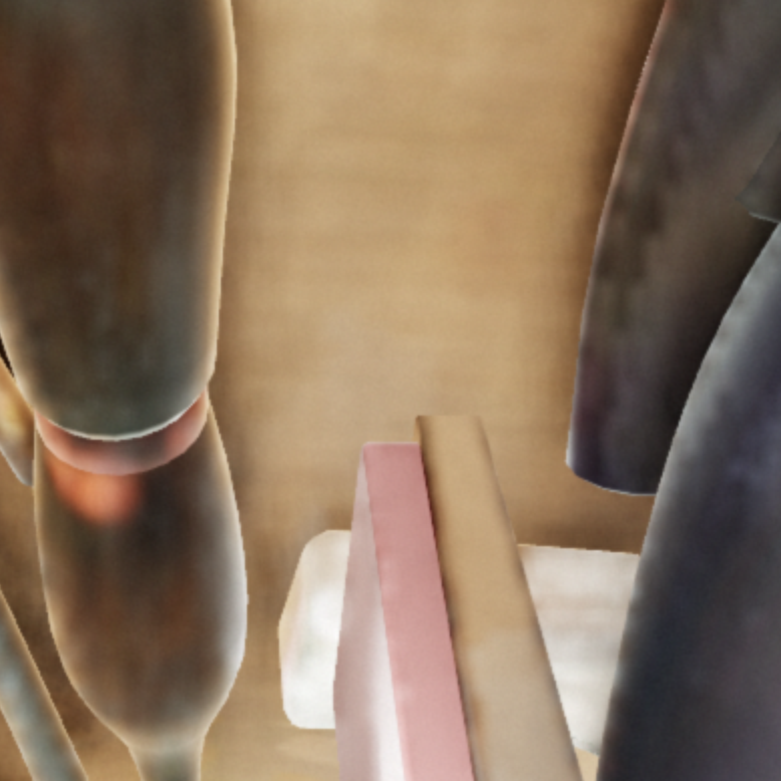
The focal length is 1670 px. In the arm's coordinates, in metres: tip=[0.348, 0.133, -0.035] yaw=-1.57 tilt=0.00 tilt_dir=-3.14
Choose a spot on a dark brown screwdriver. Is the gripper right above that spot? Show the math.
Dark brown screwdriver: at (83, 167)
Where the gripper would land: (120, 373)
Gap right in the picture ≈ -0.002 m
Gap up in the picture ≈ 0.018 m
Picture right, in the arm's axes = (cos(yaw), sin(yaw)) = (cos(-1.57), sin(-1.57)) = (0.001, -1.000)
Picture up, in the arm's axes = (-sin(yaw), cos(yaw)) = (1.000, 0.001)
Move = gap right · picture right + gap up · picture up = -0.002 · (0.001, -1.000) + 0.018 · (1.000, 0.001) = (0.018, 0.002) m
Goal = tip + move = (0.348, 0.133) + (0.018, 0.002) = (0.366, 0.135) m
Distance to move = √(0.018² + 0.002²) = 0.018 m
Lined up (within 0.02 m)? 0.018 < 0.02, so yes
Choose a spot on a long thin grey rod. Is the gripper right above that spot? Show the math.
Long thin grey rod: at (61, 767)
Where the gripper would land: (120, 373)
Gap right in the picture ≈ -0.006 m
Gap up in the picture ≈ -0.063 m
Picture right, in the arm's axes = (cos(yaw), sin(yaw)) = (cos(-1.57), sin(-1.57)) = (0.001, -1.000)
Picture up, in the arm's axes = (-sin(yaw), cos(yaw)) = (1.000, 0.001)
Move = gap right · picture right + gap up · picture up = -0.006 · (0.001, -1.000) + (-0.063) · (1.000, 0.001) = (-0.063, 0.006) m
Goal = tip + move = (0.348, 0.133) + (-0.063, 0.006) = (0.285, 0.139) m
Distance to move = √((-0.063)² + 0.006²) = 0.063 m
Lined up (within 0.02 m)? 0.063 ≥ 0.02, so no
